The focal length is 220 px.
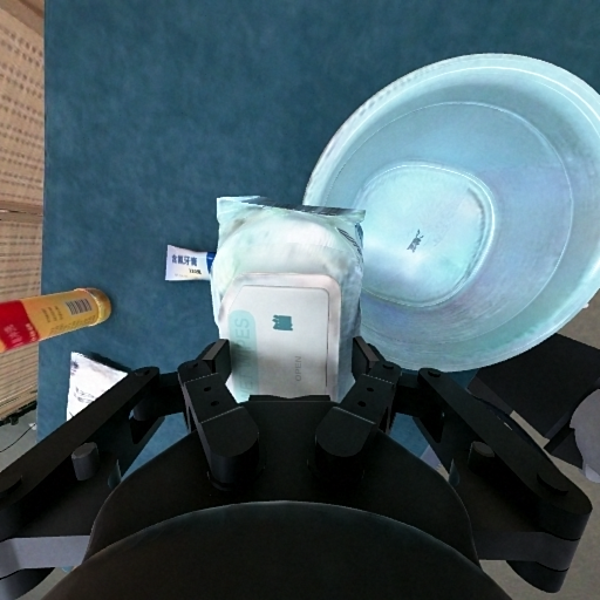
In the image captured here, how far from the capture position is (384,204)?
0.28m

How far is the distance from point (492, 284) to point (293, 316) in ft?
0.88

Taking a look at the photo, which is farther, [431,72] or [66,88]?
[66,88]

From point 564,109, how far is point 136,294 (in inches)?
20.77

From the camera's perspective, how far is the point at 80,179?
1.111 feet

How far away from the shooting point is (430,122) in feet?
0.70

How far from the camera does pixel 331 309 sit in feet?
0.40

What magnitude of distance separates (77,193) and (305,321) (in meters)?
0.45

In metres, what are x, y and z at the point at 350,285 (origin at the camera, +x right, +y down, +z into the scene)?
(0.030, -0.009, 0.132)

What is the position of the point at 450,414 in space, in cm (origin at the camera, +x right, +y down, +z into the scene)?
(5.3, 4.0, 7.9)

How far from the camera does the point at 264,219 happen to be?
0.513ft

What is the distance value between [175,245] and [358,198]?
10.73 inches

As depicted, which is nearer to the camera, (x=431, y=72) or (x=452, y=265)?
(x=431, y=72)

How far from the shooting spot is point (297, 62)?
10.32 inches

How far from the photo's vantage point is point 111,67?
296mm

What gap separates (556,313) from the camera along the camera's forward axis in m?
0.20

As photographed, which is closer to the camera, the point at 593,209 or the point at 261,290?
the point at 261,290
